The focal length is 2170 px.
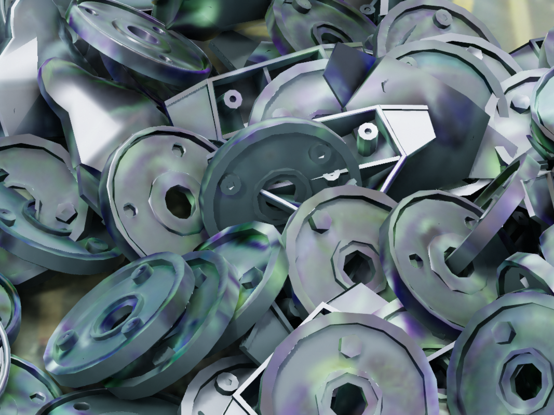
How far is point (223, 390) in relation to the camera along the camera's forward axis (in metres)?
0.536

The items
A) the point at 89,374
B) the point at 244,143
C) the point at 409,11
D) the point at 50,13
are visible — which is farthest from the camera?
the point at 409,11

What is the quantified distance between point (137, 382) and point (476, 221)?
0.104m

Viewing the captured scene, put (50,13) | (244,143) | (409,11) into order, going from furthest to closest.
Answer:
(409,11) → (50,13) → (244,143)

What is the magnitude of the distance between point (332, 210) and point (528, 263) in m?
0.055

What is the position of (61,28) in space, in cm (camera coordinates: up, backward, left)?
(5.0, -60.3, 6.0)

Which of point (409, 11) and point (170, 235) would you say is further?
point (409, 11)

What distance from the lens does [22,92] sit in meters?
0.586

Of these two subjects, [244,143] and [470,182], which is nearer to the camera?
[244,143]

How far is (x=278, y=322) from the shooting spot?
1.773 feet

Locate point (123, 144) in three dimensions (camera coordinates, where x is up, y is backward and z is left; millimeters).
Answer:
(17, -569, 40)

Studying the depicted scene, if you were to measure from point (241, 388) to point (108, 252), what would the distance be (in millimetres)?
61

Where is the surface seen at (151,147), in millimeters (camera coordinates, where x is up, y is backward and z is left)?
(16, -575, 33)

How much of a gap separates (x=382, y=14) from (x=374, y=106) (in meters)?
0.070

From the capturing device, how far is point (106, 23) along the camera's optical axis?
1.984ft

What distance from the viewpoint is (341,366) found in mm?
524

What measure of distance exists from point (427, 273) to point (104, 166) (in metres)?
0.091

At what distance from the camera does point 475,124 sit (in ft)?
1.957

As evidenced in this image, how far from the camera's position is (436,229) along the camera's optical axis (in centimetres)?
56.1

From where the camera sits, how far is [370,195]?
56.1cm

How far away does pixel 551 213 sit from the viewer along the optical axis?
563 mm

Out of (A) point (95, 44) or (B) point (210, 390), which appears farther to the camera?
(A) point (95, 44)
